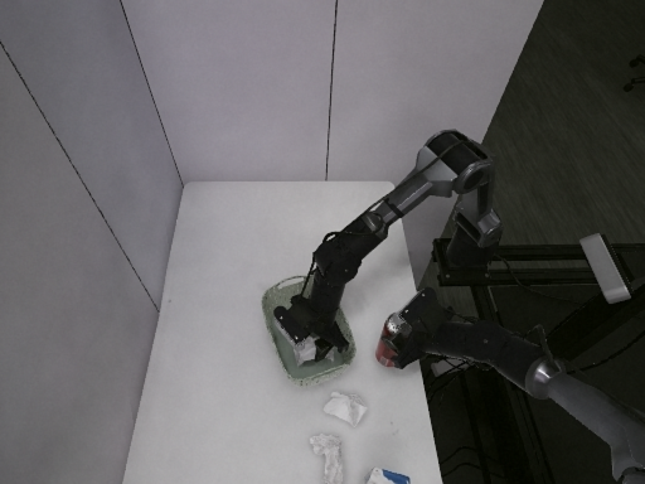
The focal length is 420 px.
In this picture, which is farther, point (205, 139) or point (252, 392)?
point (205, 139)

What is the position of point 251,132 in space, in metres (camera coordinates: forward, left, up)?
(1.044, 0.178, 0.273)

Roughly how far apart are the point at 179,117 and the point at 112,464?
73.4cm

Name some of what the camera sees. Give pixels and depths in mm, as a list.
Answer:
- white crumpled tissue [347,403]: 814 mm

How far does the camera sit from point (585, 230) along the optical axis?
2.110m

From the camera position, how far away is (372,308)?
3.146ft

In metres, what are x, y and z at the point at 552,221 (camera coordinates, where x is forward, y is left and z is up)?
(2.136, -1.179, 0.107)

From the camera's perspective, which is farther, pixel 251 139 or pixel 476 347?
pixel 251 139

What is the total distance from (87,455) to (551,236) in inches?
83.13

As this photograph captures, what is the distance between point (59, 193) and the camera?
54.5 centimetres

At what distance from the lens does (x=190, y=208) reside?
111.4 cm

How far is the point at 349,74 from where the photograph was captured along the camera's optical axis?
3.043 ft

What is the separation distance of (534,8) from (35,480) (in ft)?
3.678

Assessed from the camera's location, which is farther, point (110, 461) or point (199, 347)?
point (199, 347)

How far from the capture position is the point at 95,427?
2.093ft

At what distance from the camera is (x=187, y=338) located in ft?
2.942

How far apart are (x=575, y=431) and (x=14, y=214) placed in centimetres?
100.2

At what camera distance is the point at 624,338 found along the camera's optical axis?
3.121 ft
